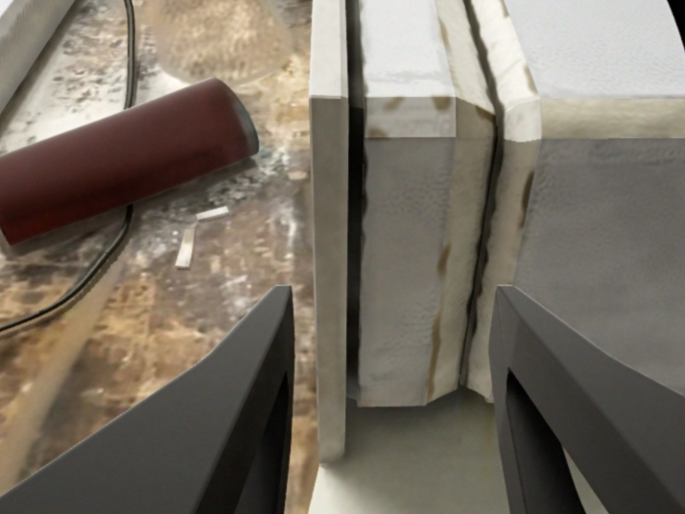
Question: Say how far the spot at pixel (223, 487) is from the black cord seen at (126, 227).
[A] 14.3 centimeters [B] 24.6 centimeters
Answer: B

Question: depth of the dark red cylinder seen at (57, 168)
[A] 7.6 centimeters [B] 3.9 centimeters [C] 29.3 centimeters [D] 15.0 centimeters
Answer: C

Question: how far is it the spot at pixel (146, 450) to the spot at pixel (460, 79)
[A] 24.4 centimeters [B] 12.6 centimeters
Answer: B

Question: What's the camera depth reading for the spot at pixel (223, 487)?
[A] 1.9 centimeters [B] 7.1 centimeters [C] 3.7 centimeters [D] 13.6 centimeters
Answer: B

